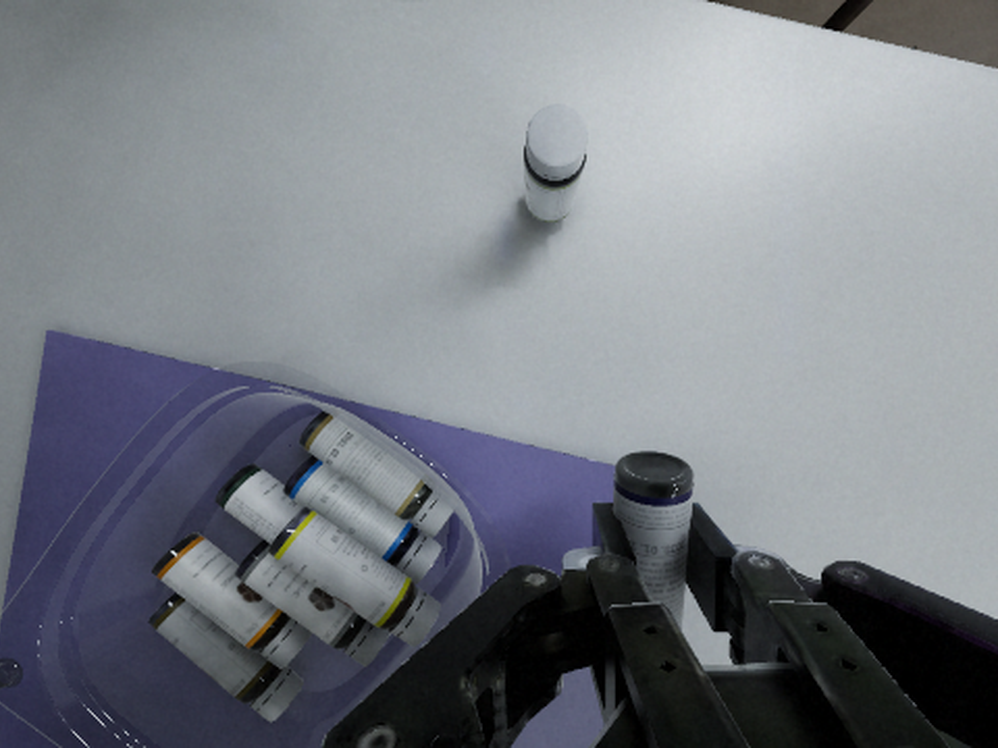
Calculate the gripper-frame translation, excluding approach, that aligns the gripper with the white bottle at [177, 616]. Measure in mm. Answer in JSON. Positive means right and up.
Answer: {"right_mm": -208, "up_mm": -71}
